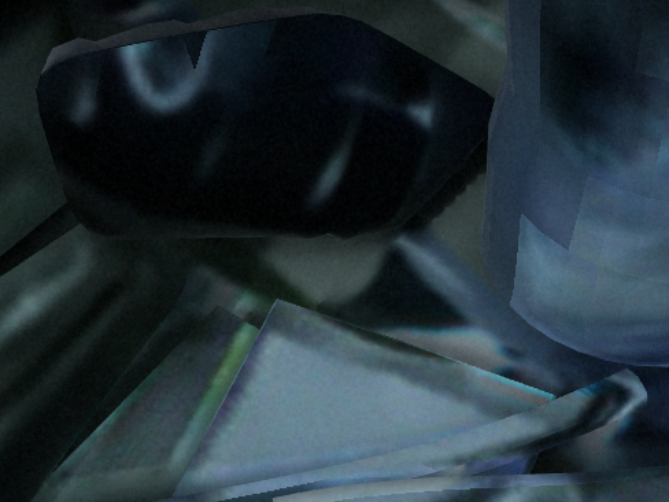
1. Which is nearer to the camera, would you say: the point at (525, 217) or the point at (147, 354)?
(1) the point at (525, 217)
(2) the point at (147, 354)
(1)
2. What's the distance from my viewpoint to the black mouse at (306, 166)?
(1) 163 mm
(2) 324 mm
(1)
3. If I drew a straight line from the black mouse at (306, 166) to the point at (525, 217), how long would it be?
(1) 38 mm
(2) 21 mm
(1)
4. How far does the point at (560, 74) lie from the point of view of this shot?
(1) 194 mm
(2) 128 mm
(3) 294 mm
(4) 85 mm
(2)
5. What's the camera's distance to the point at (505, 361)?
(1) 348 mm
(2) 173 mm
(2)
